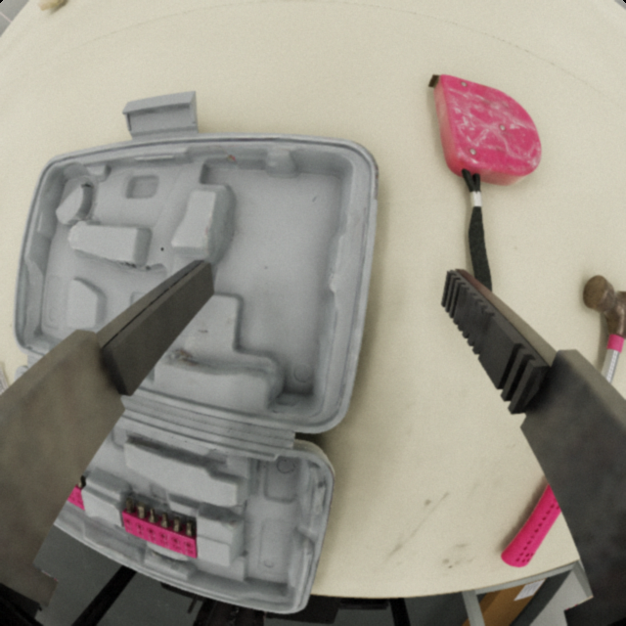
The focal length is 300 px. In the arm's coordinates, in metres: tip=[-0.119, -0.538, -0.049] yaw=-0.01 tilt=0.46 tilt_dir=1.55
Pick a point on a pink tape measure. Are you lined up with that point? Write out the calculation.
Pink tape measure: at (512, 141)
Going straight down, the gripper lands at: (328, 286)
Gap right in the picture ≈ 0.090 m
Gap up in the picture ≈ 0.078 m
Picture right, in the arm's axes = (cos(yaw), sin(yaw)) = (cos(-0.01), sin(-0.01)) = (1.000, -0.010)
Picture up, in the arm's axes = (-sin(yaw), cos(yaw)) = (0.010, 1.000)
Move = gap right · picture right + gap up · picture up = 0.090 · (1.000, -0.010) + 0.078 · (0.010, 1.000) = (0.091, 0.077) m
New position = tip + move = (-0.119, -0.538) + (0.091, 0.077) = (-0.028, -0.461) m
Length of the move = √(0.091² + 0.077²) = 0.119 m
Lined up (within 0.02 m)? 0.119 ≥ 0.02, so no
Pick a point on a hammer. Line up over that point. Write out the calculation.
Hammer: at (615, 311)
Going straight down, the gripper lands at: (328, 286)
Gap right in the picture ≈ 0.166 m
Gap up in the picture ≈ -0.004 m
Picture right, in the arm's axes = (cos(yaw), sin(yaw)) = (cos(-0.01), sin(-0.01)) = (1.000, -0.010)
Picture up, in the arm's axes = (-sin(yaw), cos(yaw)) = (0.010, 1.000)
Move = gap right · picture right + gap up · picture up = 0.166 · (1.000, -0.010) + (-0.004) · (0.010, 1.000) = (0.166, -0.006) m
New position = tip + move = (-0.119, -0.538) + (0.166, -0.006) = (0.047, -0.544) m
Length of the move = √(0.166² + (-0.006)²) = 0.166 m
Lined up before the move (within 0.02 m)? 0.166 ≥ 0.02, so no
